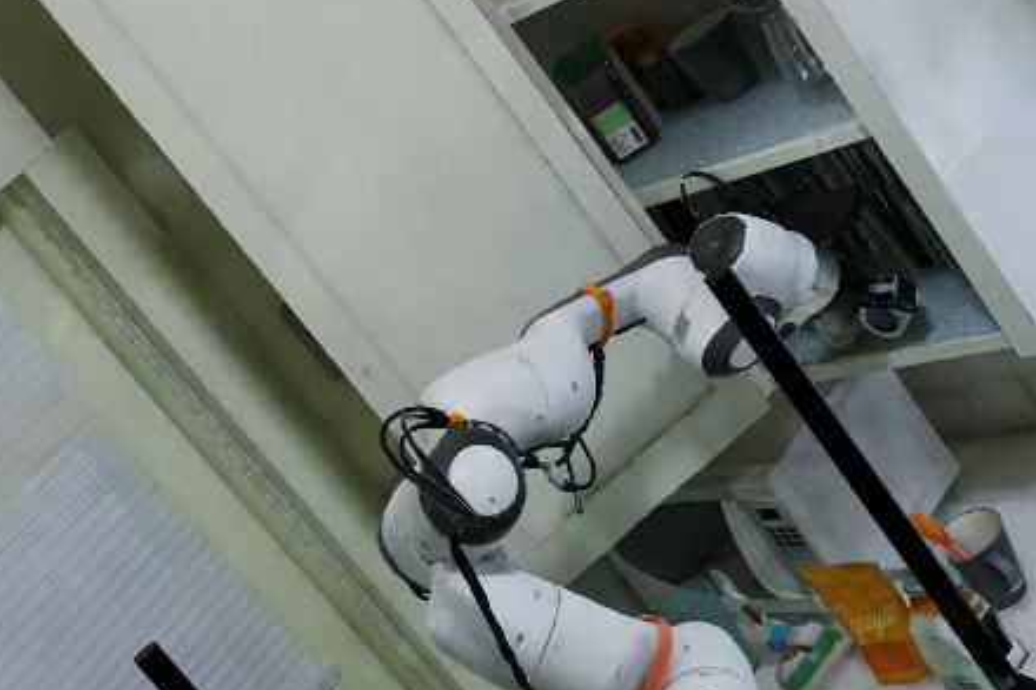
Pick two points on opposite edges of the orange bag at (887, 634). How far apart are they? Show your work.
Real span ≈ 18.1 cm
Opposite edges: (835, 562), (920, 680)
Apparent span = √((920 - 835)² + (680 - 562)²) = 145 px
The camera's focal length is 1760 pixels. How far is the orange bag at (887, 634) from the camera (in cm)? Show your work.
Distance = focal length · real span / apparent span = 1760 · 18.1 / 145 = 219.7 cm
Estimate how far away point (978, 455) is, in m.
2.526
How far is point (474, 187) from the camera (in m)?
2.108
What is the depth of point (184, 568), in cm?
233.3
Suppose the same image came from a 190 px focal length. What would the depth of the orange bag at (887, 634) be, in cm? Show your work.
Distance = focal length · real span / apparent span = 190 · 18.1 / 145 = 23.7 cm
